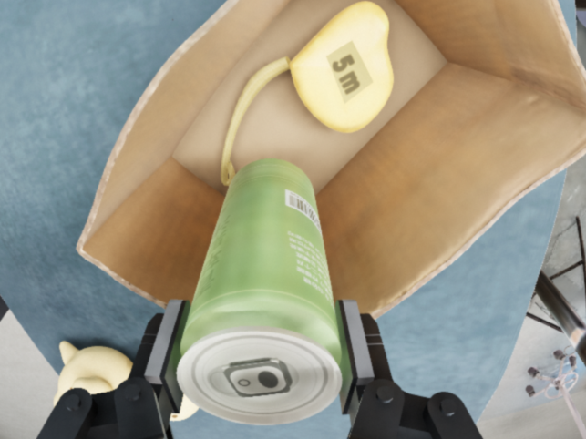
So how far is the yellow tape measure at <354, 43> from the green drink can at <246, 327>?
~20.2 cm.

How far is the green drink can at <246, 327> from me, looking through this camera?
~9.2 cm.

If I'm looking through this camera, how far away is the yellow tape measure at <354, 43>?
~21.8 cm.

